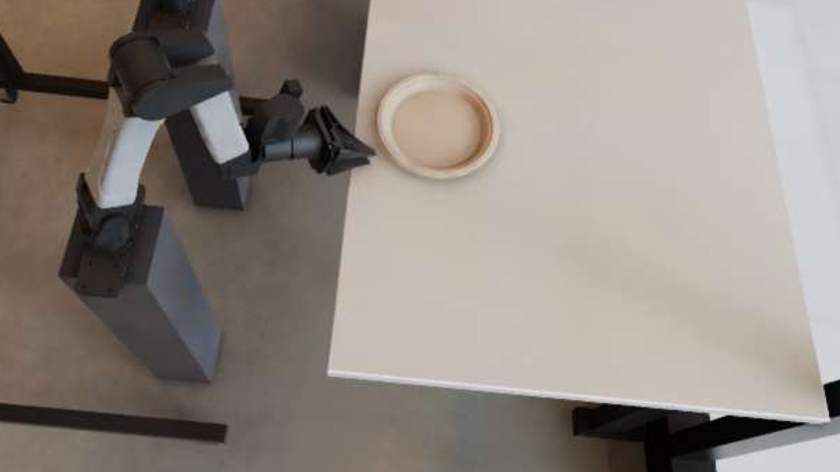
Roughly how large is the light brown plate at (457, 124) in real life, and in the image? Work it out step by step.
Real size ≈ 22.5 cm
Opposite edges: (381, 98), (491, 153)
Apparent size = √((491 − 381)² + (153 − 98)²) = 123 px
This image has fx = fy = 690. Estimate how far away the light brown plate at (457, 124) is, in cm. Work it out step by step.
Depth = focal length × real size / apparent size = 690 × 22.5 / 123 = 126.2 cm
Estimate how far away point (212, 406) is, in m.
1.751
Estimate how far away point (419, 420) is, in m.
1.777
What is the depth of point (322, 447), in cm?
172.9
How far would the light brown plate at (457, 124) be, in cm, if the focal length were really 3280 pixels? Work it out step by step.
Depth = focal length × real size / apparent size = 3280 × 22.5 / 123 = 600.0 cm
